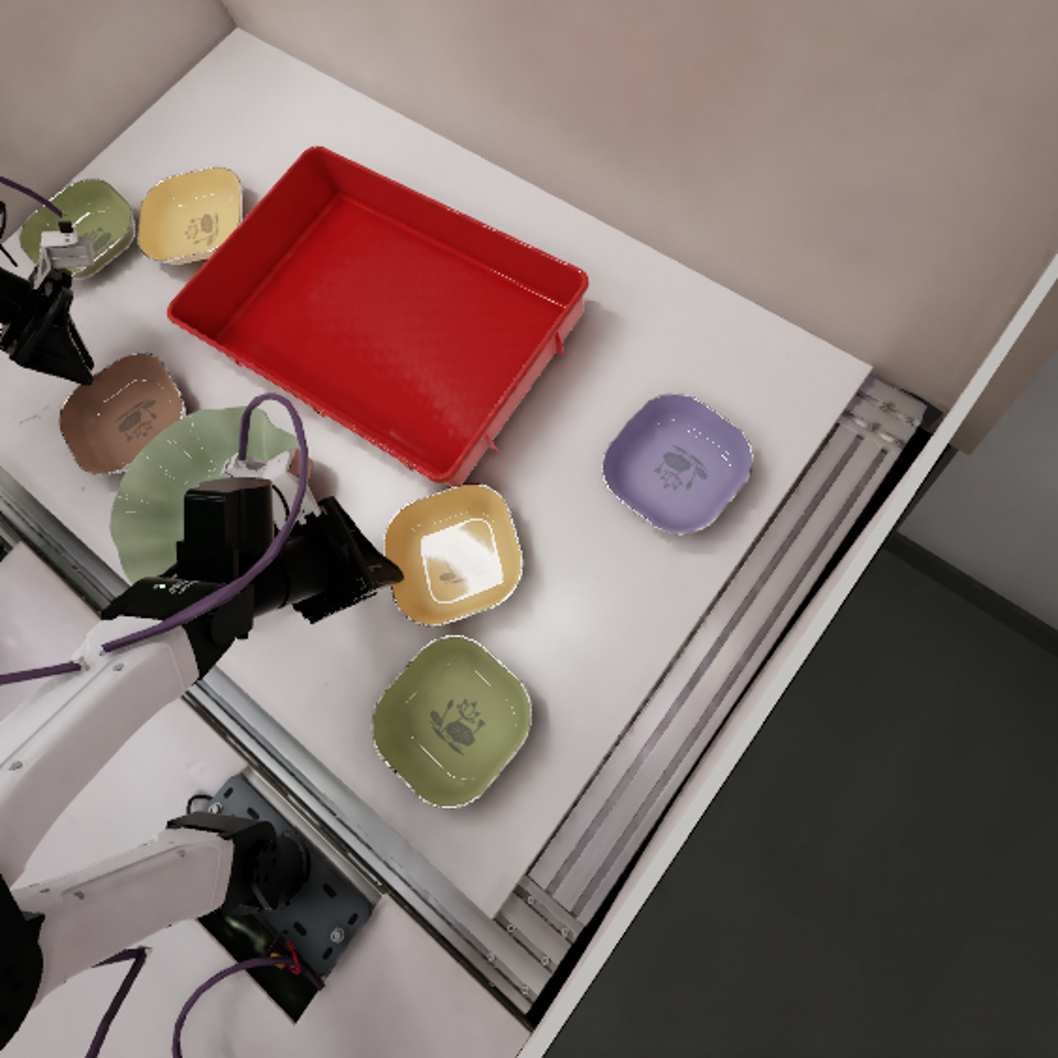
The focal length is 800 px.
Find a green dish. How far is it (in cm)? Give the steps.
Position in the image: (448, 703)
Endpoints: (397, 775), (506, 667)
Apparent size = √((506 − 397)² + (775 − 667)²) = 153 px
Real size ≈ 14.4 cm
Depth = focal length × real size ÷ apparent size = 800 × 14.4 ÷ 153 = 75.3 cm
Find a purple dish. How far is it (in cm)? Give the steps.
Position in the image: (700, 470)
Endpoints: (627, 422), (728, 503)
Apparent size = √((728 − 627)² + (503 − 422)²) = 129 px
Real size ≈ 14.2 cm
Depth = focal length × real size ÷ apparent size = 800 × 14.2 ÷ 129 = 88.1 cm
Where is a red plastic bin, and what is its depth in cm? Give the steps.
Position in the image: (341, 303)
Endpoints: (317, 411), (443, 203)
Apparent size = √((443 − 317)² + (411 − 203)²) = 243 px
Real size ≈ 29.5 cm
Depth = focal length × real size ÷ apparent size = 800 × 29.5 ÷ 243 = 97.1 cm
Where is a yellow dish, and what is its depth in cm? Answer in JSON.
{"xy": [183, 200], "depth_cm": 112.1}
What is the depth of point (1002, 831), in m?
1.40
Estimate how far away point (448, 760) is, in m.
0.81
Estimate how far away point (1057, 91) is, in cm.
50.5
